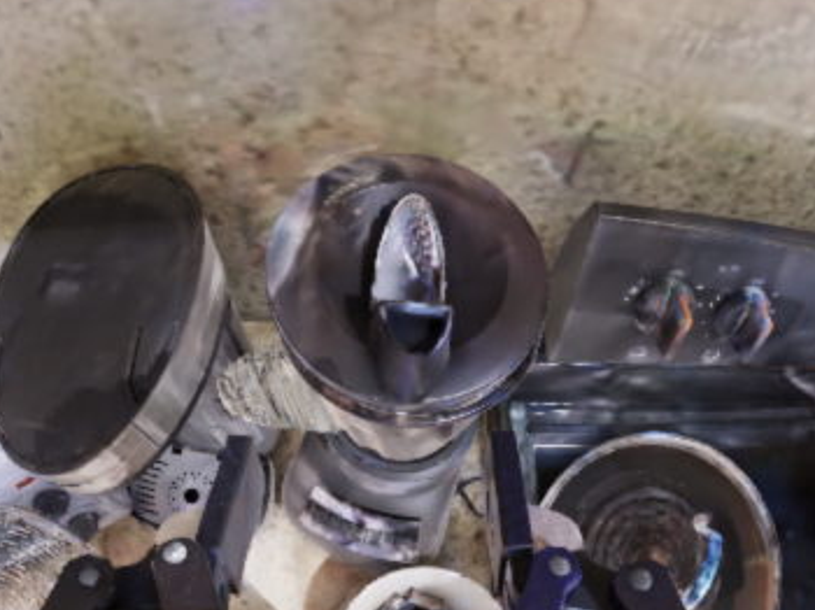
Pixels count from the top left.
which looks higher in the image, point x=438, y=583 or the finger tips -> the finger tips
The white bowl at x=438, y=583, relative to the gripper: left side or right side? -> right
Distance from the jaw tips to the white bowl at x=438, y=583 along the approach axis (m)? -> around 0.175 meters
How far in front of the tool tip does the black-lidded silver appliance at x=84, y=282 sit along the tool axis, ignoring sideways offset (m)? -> around 0.165 meters
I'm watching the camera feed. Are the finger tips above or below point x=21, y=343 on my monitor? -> below
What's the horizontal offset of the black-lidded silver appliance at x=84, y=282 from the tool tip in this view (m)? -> 0.187 meters left
